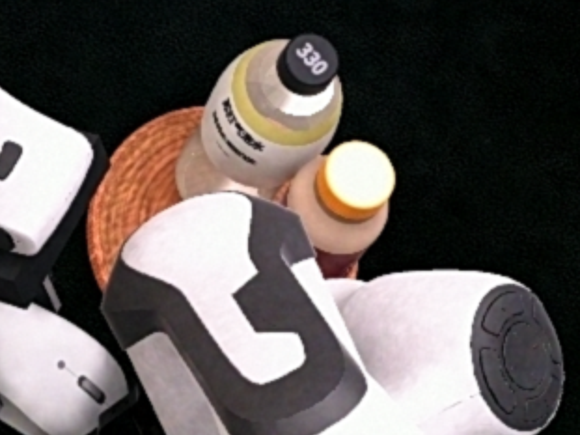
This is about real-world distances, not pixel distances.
distance from the spot at (36, 137) to the spot at (498, 127) is roughly 1.7 feet
Measured point to point, the spot at (129, 165) and the spot at (237, 256) are 1.8 feet apart.
The spot at (207, 105) is more remote from the camera than the spot at (237, 256) by 1.5 feet.
The z-distance from the camera to the spot at (129, 165) is 8.6 feet.
The distance between the lens and the spot at (36, 137) is 7.4 feet.
